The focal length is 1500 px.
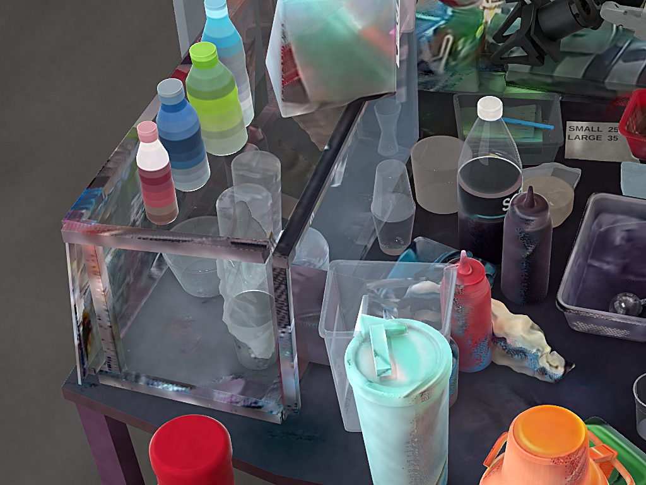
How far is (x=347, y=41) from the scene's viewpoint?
194.9cm

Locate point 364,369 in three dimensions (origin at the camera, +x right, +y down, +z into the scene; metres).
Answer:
(0.048, 0.148, 1.758)

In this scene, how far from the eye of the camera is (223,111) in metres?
1.902

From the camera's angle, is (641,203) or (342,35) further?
(641,203)

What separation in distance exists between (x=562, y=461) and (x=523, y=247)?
0.570 metres

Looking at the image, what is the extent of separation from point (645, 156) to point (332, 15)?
2.138 ft

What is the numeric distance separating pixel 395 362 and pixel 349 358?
54mm

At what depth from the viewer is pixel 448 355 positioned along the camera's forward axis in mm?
1759

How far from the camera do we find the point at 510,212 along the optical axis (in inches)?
80.81

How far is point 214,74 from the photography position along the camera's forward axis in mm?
1878

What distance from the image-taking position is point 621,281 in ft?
6.991

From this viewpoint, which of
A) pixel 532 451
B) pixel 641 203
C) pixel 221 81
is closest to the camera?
pixel 532 451

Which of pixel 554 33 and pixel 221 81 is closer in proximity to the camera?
pixel 221 81

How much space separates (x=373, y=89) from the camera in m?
2.002

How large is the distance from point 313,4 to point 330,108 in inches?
6.27

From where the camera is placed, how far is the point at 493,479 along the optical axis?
63.24 inches

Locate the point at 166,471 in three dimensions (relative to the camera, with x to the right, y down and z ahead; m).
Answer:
(-0.183, 0.267, 1.758)
